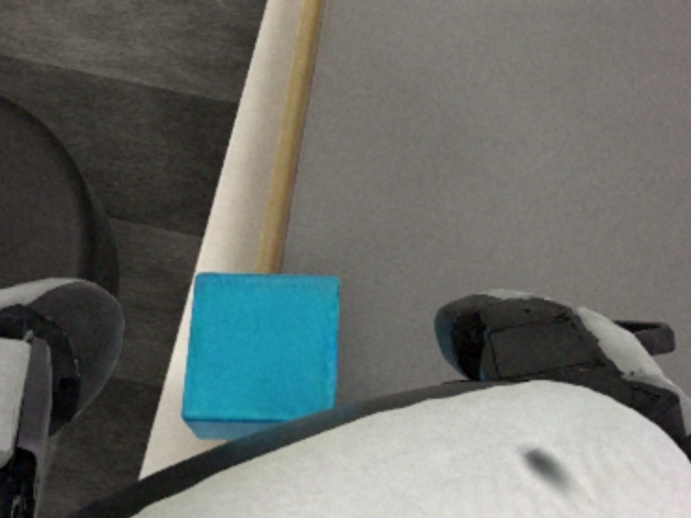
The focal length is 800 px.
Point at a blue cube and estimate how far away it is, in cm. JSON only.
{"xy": [246, 364], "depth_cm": 20.5}
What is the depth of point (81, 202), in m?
0.881
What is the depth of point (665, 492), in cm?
7.7
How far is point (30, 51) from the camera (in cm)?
117.9
